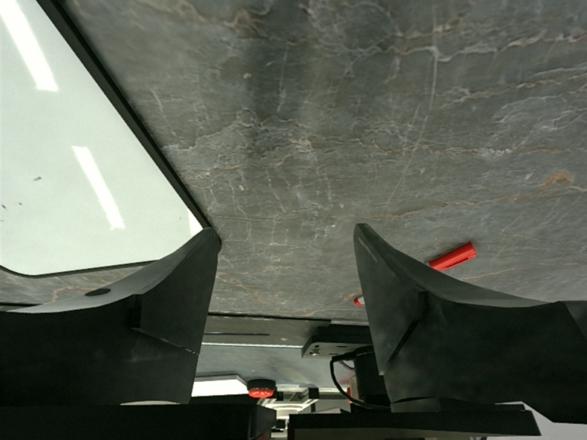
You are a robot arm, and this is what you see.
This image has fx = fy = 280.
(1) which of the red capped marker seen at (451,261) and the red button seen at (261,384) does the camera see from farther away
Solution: The red button, by depth.
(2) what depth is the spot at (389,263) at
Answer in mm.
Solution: Close to 97 mm.
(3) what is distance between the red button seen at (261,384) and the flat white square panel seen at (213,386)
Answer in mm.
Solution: Straight line: 124 mm.
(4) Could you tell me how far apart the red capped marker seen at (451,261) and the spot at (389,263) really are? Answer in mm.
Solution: Roughly 190 mm in a straight line.
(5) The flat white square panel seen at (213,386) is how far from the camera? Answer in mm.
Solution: Its depth is about 694 mm.
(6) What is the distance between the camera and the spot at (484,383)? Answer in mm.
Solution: Estimated at 52 mm.
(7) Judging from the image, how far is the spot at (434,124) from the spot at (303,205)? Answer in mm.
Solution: 96 mm
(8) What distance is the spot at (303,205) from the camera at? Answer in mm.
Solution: It's 206 mm away.
